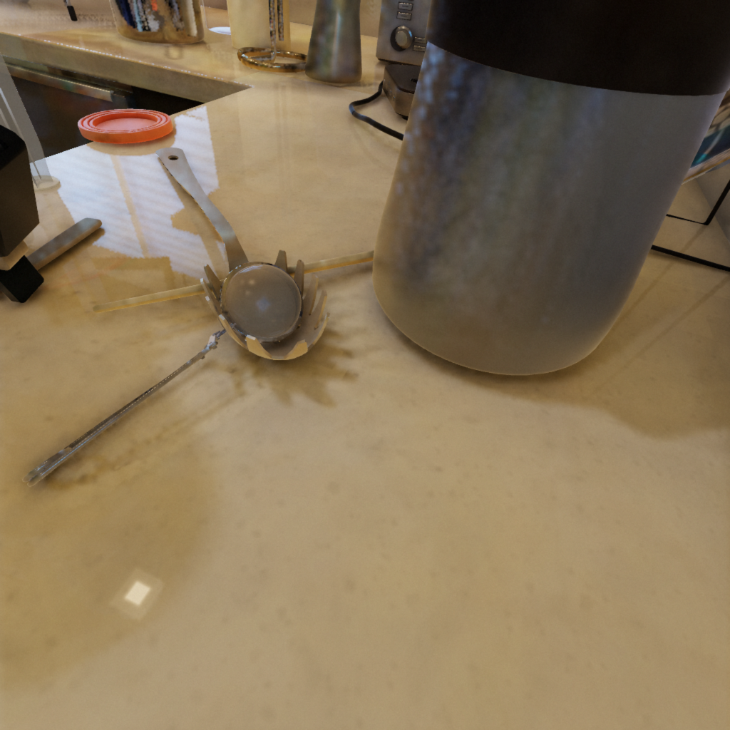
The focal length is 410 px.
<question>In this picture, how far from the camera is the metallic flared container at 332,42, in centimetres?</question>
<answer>Approximately 64.7 centimeters.</answer>
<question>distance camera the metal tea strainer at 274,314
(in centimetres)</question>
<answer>Its depth is about 21.3 centimeters.</answer>
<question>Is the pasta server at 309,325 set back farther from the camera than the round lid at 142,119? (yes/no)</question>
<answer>No.</answer>
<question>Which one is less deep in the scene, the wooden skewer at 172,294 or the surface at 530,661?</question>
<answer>The nearer one is the surface at 530,661.</answer>
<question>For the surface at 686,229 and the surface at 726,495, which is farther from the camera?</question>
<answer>The surface at 686,229, by depth.</answer>
